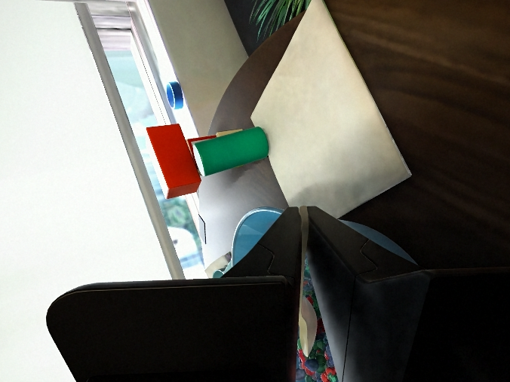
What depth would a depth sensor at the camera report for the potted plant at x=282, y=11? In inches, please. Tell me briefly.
Somewhere near 32.7 in.

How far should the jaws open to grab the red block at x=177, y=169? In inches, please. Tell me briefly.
The red block at x=177, y=169: about 1.4 in.

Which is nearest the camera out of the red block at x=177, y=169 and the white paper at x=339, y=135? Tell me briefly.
The closer one is the white paper.

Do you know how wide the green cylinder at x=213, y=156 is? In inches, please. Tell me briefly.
I'd put it at 1.1 in.

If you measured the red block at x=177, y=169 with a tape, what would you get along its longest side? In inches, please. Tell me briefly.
Looks like 2.5 in.

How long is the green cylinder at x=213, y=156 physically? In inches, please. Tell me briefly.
Roughly 2.5 in.

